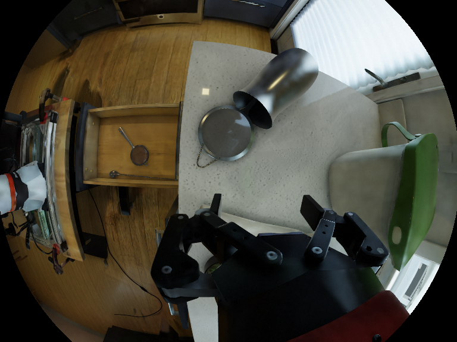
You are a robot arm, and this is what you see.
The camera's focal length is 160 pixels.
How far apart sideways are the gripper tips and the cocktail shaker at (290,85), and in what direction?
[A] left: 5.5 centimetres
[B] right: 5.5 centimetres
[B]
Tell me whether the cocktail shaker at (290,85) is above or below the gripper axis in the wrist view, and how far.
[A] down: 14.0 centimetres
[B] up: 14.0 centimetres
[B]
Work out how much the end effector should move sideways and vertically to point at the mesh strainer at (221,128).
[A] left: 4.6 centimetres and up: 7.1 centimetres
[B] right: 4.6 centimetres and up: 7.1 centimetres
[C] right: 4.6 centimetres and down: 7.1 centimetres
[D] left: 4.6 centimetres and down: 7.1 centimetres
[A]
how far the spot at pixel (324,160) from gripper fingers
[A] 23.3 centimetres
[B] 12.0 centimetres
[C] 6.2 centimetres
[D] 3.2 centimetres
[A]
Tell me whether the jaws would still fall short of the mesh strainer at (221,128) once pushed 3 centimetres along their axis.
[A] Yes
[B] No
[A]
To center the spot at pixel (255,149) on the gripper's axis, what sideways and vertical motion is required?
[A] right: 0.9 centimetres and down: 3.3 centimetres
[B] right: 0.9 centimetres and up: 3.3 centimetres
[B]
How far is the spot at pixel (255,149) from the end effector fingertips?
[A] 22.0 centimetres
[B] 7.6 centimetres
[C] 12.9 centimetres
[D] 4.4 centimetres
[C]
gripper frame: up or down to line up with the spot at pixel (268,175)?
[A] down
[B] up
[A]
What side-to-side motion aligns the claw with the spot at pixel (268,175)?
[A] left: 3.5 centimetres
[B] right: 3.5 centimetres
[B]
